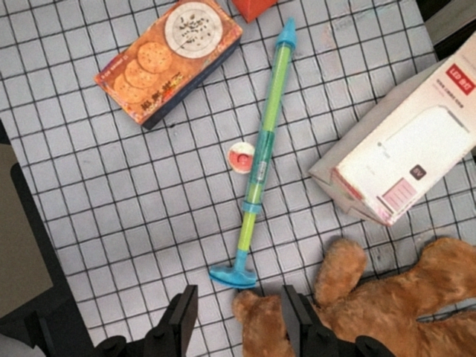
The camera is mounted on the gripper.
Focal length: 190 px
- From the wrist cam's point of view, where is the green toy pump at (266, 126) relative to the gripper's aim, horizontally and vertically, in inches?
- 1.6 inches to the right, 6.2 inches up
- Operator question: is pixel (213, 277) on the right of the gripper? (Y/N)
- N
- Homework: in the wrist camera image, how far above or below the gripper axis is pixel (255, 204), in inches?
- 1.6 inches up
- How much up or down, in tool terms, separates the jaws' aim from pixel (186, 6), in inches?
- 12.8 inches up
